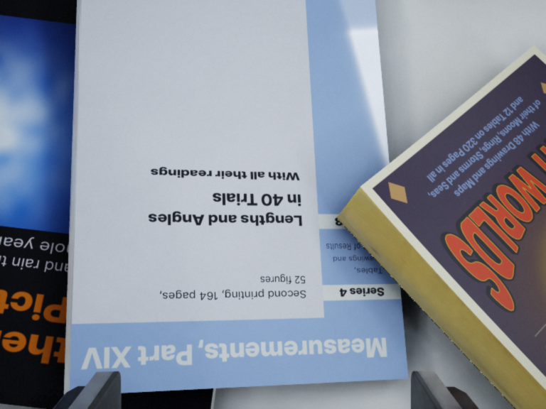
Query: Estimate how far from the lens the spot at pixel column 247, row 391 is. [millimeters]
Result: The depth is 300 mm.
Query: Quick one: depth of the spot at pixel column 233, row 60, in millimeters?
Result: It's roughly 310 mm from the lens.
Query: What is the direct line distance between the spot at pixel column 517, row 177 and the spot at pixel column 516, row 208, in millimeters?
Result: The distance is about 16 mm.
